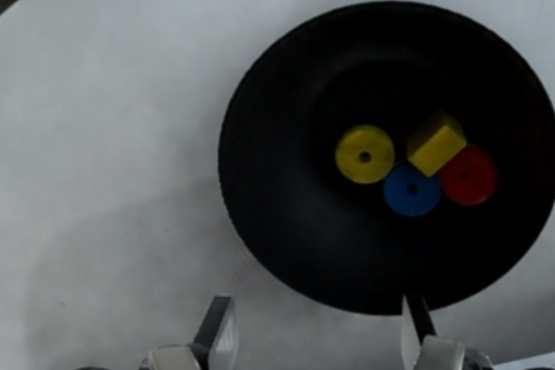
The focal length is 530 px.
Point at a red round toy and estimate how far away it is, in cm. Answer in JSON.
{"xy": [451, 177], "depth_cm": 31.5}
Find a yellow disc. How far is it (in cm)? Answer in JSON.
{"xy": [352, 157], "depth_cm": 32.0}
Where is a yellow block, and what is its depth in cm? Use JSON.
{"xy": [430, 139], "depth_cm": 29.1}
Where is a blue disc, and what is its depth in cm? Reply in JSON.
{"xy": [403, 172], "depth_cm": 32.1}
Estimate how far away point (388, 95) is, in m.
0.314
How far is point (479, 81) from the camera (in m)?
0.294
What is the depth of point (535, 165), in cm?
28.0
